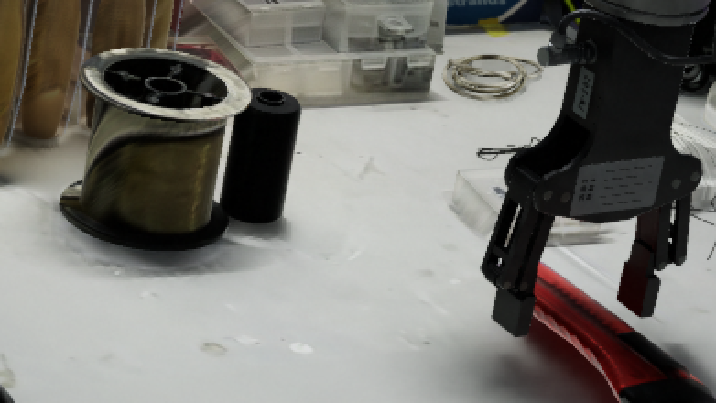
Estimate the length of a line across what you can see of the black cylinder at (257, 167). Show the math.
Actual size: about 6.1 cm
Opposite edges: (247, 223), (272, 90)
Size in the image = sqrt((272 - 247)^2 + (223 - 90)^2) = 135 px
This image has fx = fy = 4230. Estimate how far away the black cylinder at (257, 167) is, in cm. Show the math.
Depth = focal length * actual size / size in the image = 4230 * 6.1 / 135 = 191.1 cm
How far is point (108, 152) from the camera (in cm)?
185.7
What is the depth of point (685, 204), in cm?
183.7
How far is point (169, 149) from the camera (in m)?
1.849
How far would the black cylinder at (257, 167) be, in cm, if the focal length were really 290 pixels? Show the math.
Depth = focal length * actual size / size in the image = 290 * 6.1 / 135 = 13.1 cm
